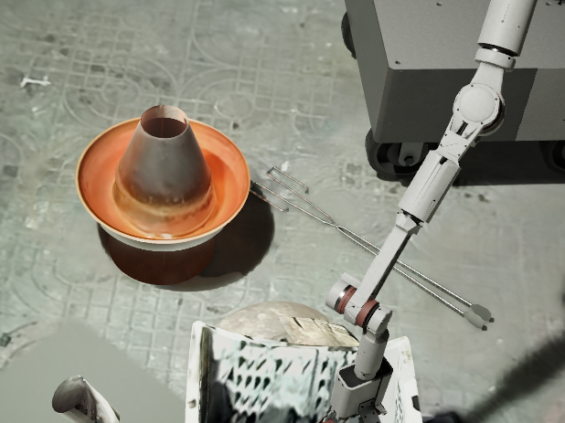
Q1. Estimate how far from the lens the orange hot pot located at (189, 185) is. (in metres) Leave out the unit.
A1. 2.32

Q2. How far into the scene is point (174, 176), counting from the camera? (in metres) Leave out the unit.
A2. 2.29

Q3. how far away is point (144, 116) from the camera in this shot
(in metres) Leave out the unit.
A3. 2.31

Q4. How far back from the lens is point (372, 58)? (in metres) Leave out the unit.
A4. 2.48

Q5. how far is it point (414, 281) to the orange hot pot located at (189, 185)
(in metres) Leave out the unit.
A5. 0.50

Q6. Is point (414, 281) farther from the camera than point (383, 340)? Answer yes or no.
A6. Yes

